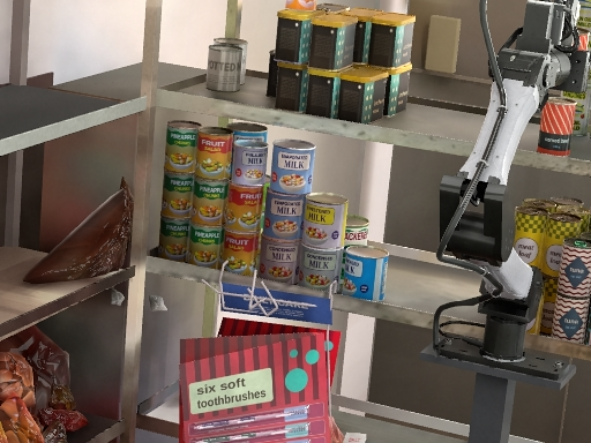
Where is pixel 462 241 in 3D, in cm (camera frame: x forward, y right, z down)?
(245.2, 23.0, 2.8)

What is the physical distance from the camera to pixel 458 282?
10.286 feet

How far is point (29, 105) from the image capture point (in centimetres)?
292.8

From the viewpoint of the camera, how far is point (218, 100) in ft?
9.76

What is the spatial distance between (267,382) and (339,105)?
18.50 inches

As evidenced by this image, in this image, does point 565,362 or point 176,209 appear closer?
point 565,362

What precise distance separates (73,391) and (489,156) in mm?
1185

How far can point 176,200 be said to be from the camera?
3.06 m

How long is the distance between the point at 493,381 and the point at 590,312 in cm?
21.6

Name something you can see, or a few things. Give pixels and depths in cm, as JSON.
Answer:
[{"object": "luncheon meat tin", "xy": [356, 90], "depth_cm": 290.0}, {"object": "blue milk can", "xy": [285, 169], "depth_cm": 295.9}, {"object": "orange fruit can", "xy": [249, 222], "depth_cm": 301.6}]

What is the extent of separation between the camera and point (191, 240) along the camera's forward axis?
306.6cm

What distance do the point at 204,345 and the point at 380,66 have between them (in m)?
0.56

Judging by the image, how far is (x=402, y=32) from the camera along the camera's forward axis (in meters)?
2.99

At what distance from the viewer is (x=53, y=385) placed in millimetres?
3113

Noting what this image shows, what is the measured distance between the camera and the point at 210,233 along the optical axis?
3.04 meters

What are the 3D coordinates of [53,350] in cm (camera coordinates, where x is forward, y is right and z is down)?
(314.6, -42.9, 22.8)

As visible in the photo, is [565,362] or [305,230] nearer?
[565,362]

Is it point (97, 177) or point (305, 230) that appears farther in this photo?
point (97, 177)
